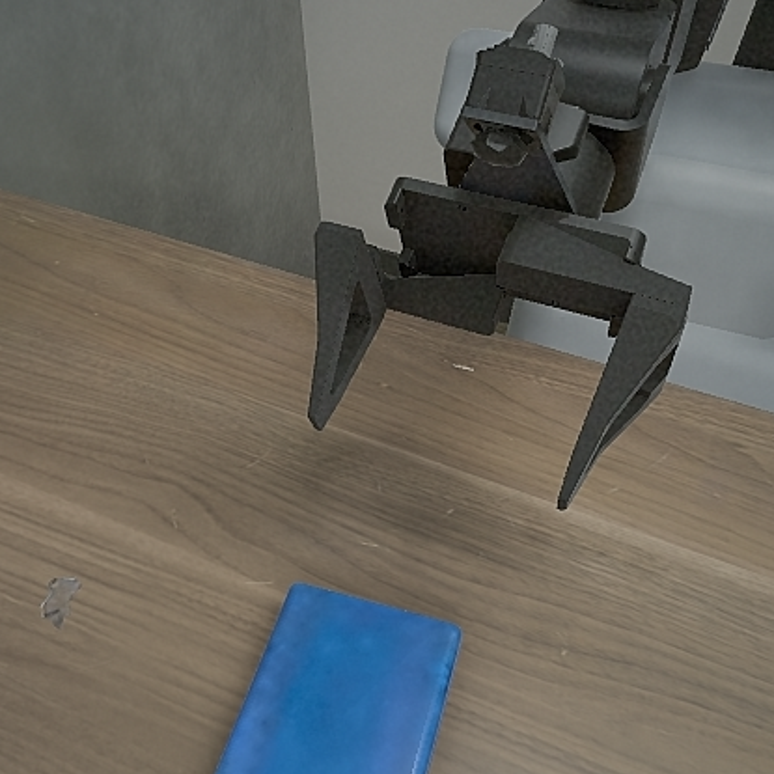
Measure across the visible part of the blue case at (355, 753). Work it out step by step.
Physical size ≈ 8.4 cm
Edge pixels: (235, 722), (428, 772)
Size in pixels = √((428 − 235)² + (772 − 722)²) = 199 px
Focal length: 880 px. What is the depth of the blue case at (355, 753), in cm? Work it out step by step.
Distance from the camera = focal length × physical size ÷ size in pixels = 880 × 8.4 ÷ 199 = 37.1 cm
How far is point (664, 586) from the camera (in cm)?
43.4
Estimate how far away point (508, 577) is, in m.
0.441
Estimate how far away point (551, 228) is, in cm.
33.4
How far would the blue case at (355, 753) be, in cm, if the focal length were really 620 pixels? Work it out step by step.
Distance from the camera = focal length × physical size ÷ size in pixels = 620 × 8.4 ÷ 199 = 26.2 cm
